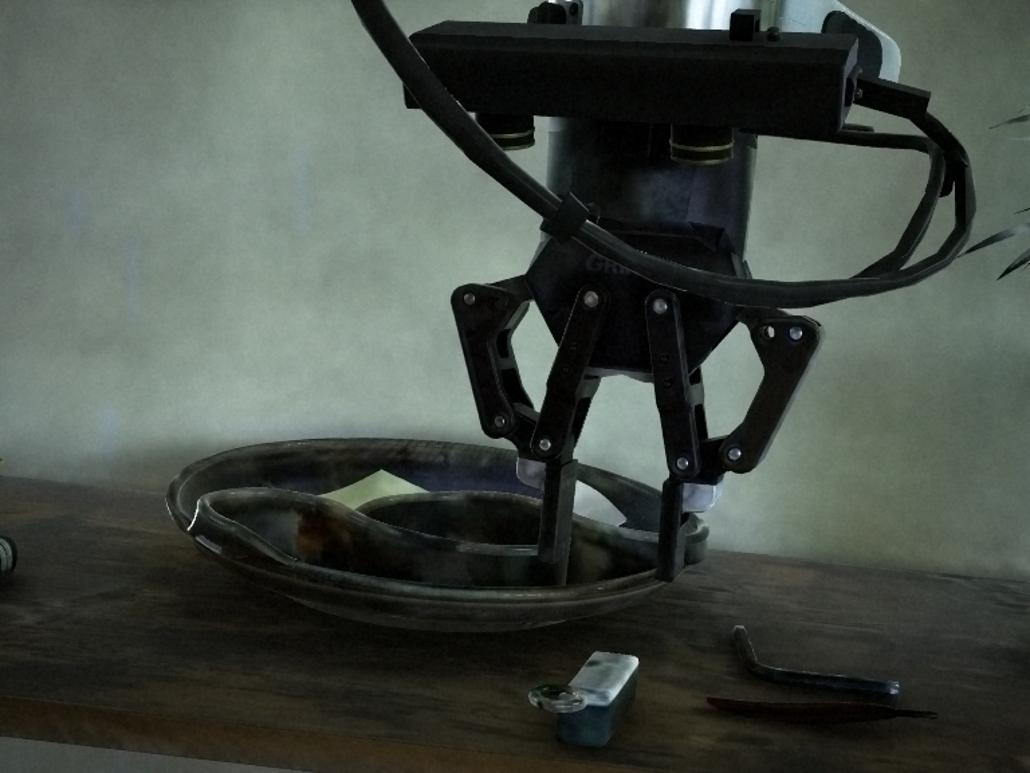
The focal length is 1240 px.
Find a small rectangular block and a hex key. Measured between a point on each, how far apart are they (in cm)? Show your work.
Small rectangular block: at (577, 715), depth ≈ 44.8 cm
Hex key: at (770, 677), depth ≈ 53.6 cm
Difference across the image ≈ 8.9 cm
Depth difference = 53.6 - 44.8 = 8.8 cm
Distance = sqrt(difference across the image^2 + depth difference^2) = sqrt(8.9^2 + 8.8^2) = 12.5 cm
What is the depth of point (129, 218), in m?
0.802
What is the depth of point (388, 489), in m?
0.701
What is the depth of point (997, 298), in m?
0.776
